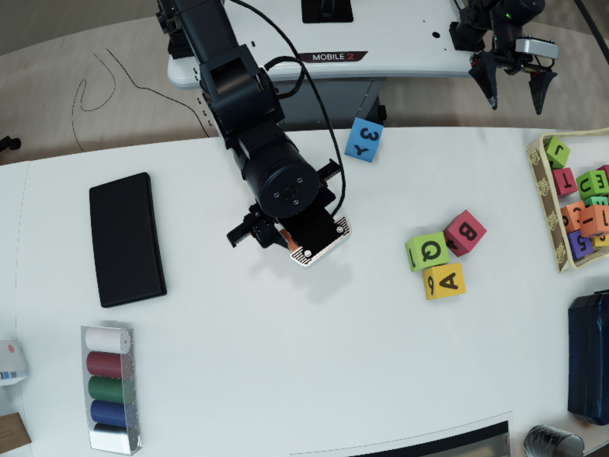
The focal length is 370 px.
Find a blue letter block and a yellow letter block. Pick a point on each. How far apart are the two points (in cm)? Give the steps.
Blue letter block: pixel (360, 141), depth ≈ 59.6 cm
Yellow letter block: pixel (436, 280), depth ≈ 54.6 cm
Gap across the image ≈ 24.5 cm
Depth gap = 59.6 − 54.6 = 5.0 cm
Straight-line distance = √(gap across the image² + depth gap²) = √(24.5² + 5.0²) = 25.0 cm
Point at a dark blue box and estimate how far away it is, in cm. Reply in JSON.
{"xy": [600, 315], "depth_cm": 52.6}
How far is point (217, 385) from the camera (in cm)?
50.2
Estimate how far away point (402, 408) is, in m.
0.53
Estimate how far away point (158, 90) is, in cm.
143.6
